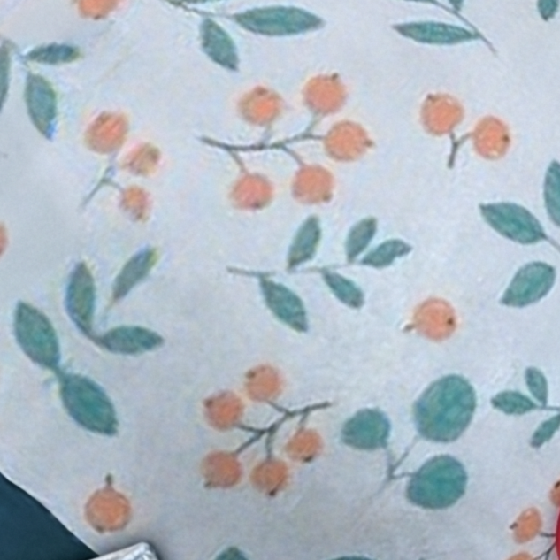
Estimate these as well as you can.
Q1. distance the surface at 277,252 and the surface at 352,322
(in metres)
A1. Just about 0.05 metres.

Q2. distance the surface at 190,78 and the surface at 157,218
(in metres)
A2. Just about 0.07 metres.

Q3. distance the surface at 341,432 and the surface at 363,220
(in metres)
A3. Just about 0.10 metres.

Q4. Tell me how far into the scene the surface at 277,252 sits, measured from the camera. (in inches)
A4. Estimated at 11 inches.

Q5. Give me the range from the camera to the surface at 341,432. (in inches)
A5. The surface at 341,432 sits about 10 inches away.

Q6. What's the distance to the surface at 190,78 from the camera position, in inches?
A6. Close to 11 inches.

